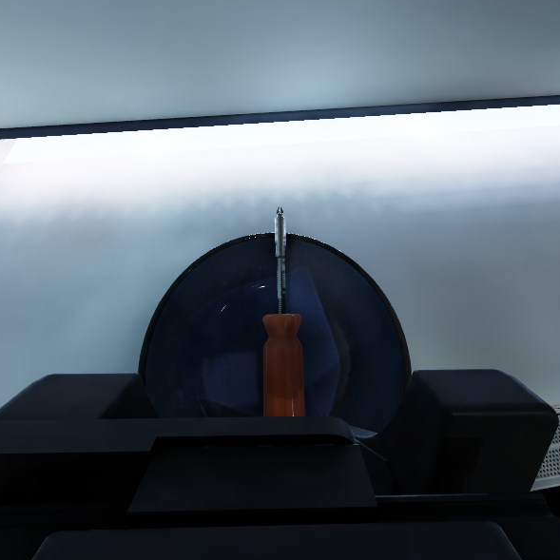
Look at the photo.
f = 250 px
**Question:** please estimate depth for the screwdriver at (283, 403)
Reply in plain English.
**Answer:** The camera is 7.0in from the screwdriver at (283, 403).

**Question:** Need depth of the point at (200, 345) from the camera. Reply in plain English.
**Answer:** Close to 8.7in.

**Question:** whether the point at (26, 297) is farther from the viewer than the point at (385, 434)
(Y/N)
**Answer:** Y

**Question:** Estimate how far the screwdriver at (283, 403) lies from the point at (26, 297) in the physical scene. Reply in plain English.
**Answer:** About 11.2in apart.

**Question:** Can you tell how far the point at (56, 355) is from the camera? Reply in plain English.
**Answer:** Depth: 9.4in.

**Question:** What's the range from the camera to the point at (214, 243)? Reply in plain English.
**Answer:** Somewhere near 11.4in.

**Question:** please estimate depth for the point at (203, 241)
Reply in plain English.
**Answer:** I'd estimate 11.4in.

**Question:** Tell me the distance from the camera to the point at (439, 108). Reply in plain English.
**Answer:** Roughly 12.7in from the viewpoint.

